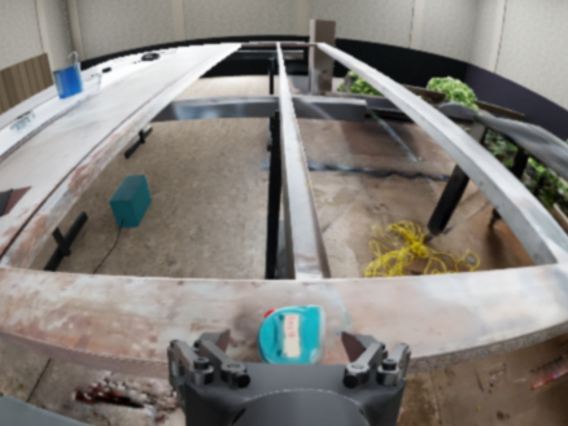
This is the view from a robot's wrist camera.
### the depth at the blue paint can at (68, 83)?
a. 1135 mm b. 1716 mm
a

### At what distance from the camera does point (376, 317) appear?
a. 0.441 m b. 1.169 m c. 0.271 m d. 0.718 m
c

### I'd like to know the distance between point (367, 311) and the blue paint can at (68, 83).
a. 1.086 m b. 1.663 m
b

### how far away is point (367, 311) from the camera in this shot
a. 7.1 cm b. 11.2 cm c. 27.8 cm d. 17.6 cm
c

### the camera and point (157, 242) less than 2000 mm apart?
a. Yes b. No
a

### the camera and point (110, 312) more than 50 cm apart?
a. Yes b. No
b

